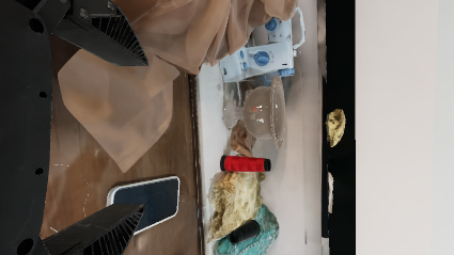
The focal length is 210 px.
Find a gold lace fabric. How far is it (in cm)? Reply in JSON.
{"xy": [237, 200], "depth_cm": 56.0}
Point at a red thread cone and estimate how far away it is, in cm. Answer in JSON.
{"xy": [225, 162], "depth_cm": 54.2}
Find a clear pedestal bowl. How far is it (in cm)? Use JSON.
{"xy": [256, 115], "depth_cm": 49.9}
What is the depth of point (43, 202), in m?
0.07
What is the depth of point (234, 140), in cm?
61.1
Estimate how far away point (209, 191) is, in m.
0.50
